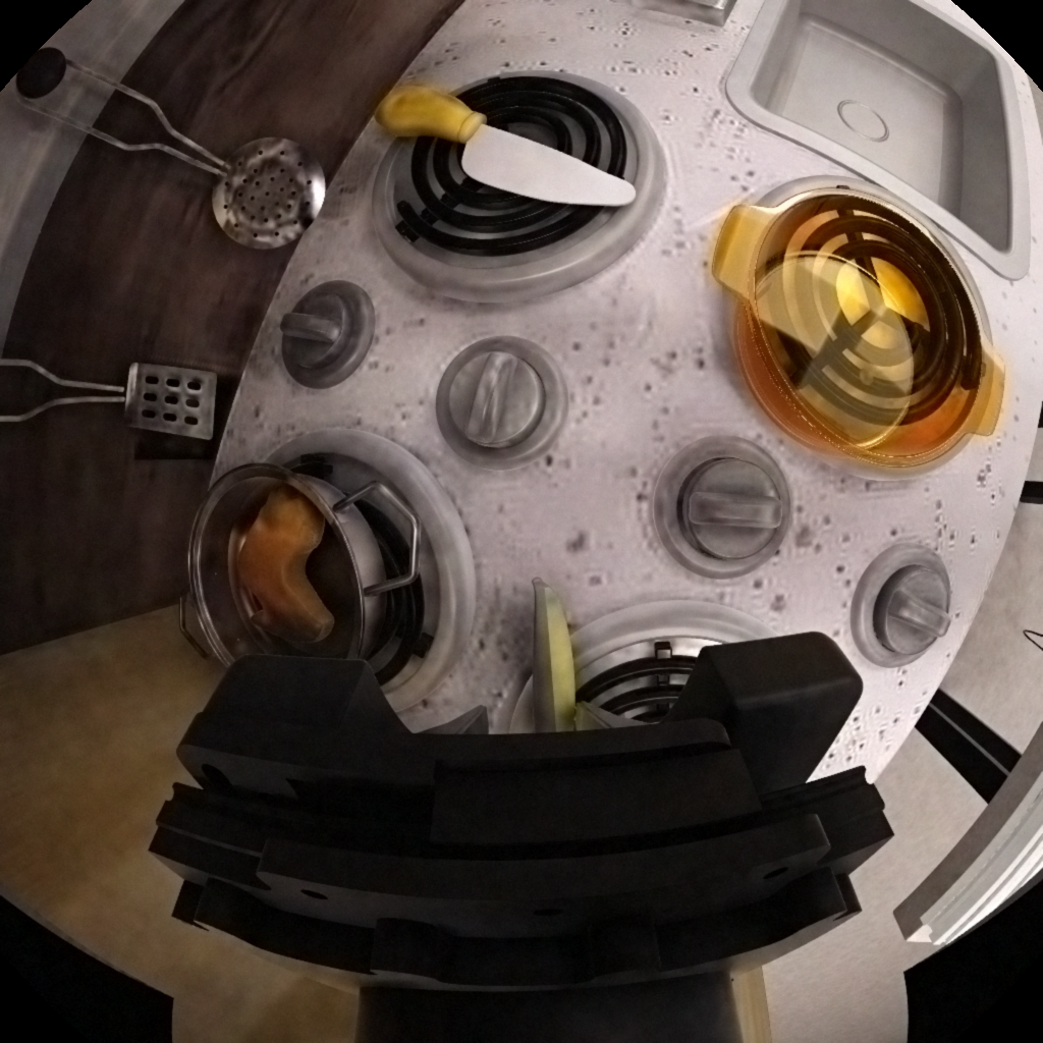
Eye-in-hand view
Input: narrower than 3 inches, the stove knob at <505, 403>? True or false?
Output: True
Input: How far back from the lens is the silver slotted spatula at <209, 389>? Don't use digits.
Output: Seven inches
